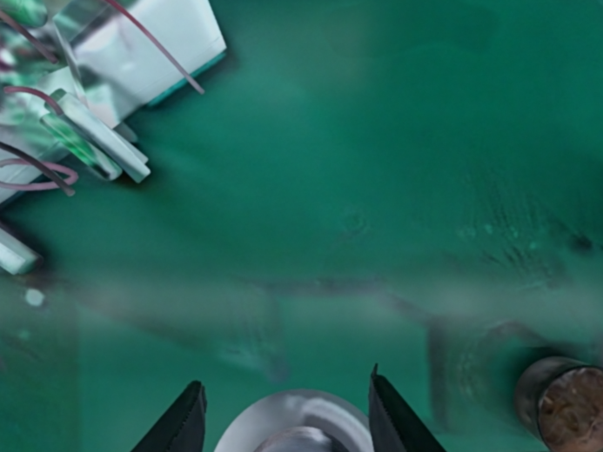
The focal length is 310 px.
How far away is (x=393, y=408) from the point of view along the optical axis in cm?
7.6

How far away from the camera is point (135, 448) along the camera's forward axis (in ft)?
0.21

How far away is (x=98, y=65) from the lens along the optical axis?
0.600 ft

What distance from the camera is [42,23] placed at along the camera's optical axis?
17.1 cm

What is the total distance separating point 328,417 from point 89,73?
225 mm

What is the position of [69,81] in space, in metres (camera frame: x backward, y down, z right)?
(-0.217, -0.104, -0.169)

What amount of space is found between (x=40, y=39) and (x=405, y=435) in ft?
0.96

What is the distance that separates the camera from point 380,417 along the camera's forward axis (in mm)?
80

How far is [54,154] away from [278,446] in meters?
0.25

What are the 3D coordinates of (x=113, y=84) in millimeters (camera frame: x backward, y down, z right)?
(-201, -93, -126)

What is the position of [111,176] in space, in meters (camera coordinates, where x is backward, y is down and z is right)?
(-0.217, -0.035, -0.139)

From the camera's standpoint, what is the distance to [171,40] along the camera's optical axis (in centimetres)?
20.2

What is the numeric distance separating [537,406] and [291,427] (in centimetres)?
18.4

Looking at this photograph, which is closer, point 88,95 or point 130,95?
point 88,95

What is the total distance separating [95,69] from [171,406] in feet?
0.66

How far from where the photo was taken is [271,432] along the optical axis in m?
0.11

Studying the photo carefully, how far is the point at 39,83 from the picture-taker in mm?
217

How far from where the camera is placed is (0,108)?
204mm

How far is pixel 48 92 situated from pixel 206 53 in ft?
0.39
